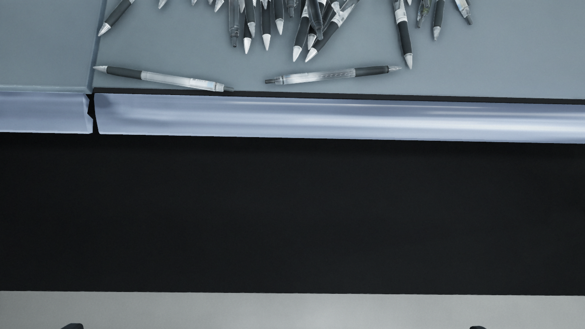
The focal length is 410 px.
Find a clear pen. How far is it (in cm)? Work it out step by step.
Position in the image: (334, 73)
Opposite edges: (265, 81), (401, 67)
Apparent size = √((401 - 265)² + (81 - 67)²) = 137 px
Actual size ≈ 14.1 cm
Distance from the camera = focal length · actual size / apparent size = 410 · 14.1 / 137 = 42.2 cm
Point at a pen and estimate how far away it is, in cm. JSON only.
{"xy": [403, 19], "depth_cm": 43.4}
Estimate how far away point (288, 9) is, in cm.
42.8
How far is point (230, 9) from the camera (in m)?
0.430
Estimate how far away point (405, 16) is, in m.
0.436
